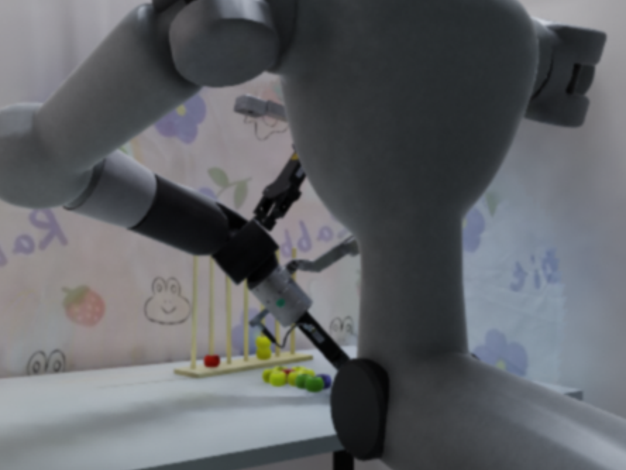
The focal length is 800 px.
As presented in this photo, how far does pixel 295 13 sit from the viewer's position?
745 mm

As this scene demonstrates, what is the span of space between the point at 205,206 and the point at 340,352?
0.278 metres

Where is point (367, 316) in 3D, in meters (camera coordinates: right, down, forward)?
(0.056, 0.086, 0.834)

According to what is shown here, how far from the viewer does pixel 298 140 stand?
835mm

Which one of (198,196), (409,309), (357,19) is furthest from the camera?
(198,196)

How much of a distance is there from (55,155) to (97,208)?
10.9cm

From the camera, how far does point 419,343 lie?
80.2 centimetres

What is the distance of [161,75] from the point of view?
2.455 feet

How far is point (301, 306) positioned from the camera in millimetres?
1117

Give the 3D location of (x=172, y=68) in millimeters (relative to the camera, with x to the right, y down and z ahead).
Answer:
(-133, -158, 752)

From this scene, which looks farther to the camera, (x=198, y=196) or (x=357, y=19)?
(x=198, y=196)

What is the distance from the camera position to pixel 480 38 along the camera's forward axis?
77.9 centimetres

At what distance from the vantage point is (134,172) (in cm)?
95.8

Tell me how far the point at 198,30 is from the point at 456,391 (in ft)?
1.302

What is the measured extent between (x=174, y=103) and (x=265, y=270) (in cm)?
38.2

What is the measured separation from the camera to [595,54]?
94.9 cm

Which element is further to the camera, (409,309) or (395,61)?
(409,309)
